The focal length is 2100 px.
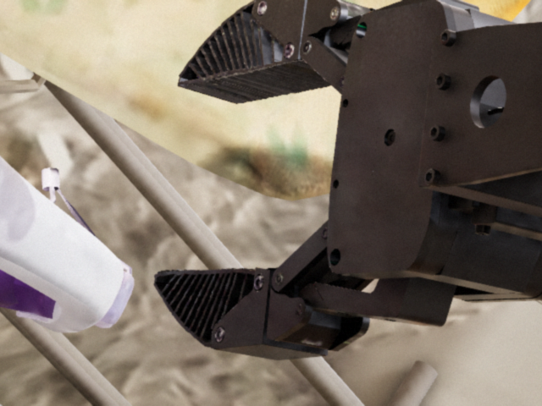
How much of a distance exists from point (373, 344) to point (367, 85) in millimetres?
1003

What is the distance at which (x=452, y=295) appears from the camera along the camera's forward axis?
2.052 ft

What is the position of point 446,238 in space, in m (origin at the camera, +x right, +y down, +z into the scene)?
(0.049, 0.010, 0.590)

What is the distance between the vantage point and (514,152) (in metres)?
0.53

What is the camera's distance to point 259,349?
2.217 ft

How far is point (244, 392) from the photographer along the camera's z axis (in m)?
1.59

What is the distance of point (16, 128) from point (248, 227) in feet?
0.68

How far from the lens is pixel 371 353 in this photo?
1608 mm

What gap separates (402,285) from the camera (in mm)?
617

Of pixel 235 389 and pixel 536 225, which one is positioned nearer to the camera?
pixel 536 225

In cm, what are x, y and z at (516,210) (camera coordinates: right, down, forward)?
(6.8, 0.2, 57.9)

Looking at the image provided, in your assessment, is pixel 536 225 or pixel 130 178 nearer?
pixel 536 225

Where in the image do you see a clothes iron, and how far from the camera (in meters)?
[47, 275], 0.751 meters

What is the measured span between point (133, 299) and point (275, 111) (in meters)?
0.81

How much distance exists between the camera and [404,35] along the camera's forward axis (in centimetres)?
61.0

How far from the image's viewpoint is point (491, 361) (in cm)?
160.7

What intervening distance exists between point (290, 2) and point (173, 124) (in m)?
0.16

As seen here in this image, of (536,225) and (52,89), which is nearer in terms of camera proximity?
(536,225)
